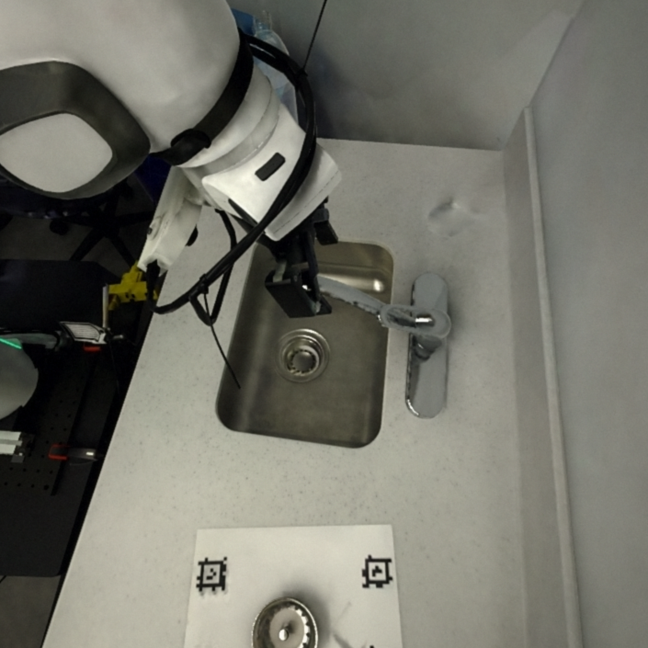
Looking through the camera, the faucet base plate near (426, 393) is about 62cm away.
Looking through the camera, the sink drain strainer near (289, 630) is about 51cm away.
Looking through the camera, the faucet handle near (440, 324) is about 57cm away.
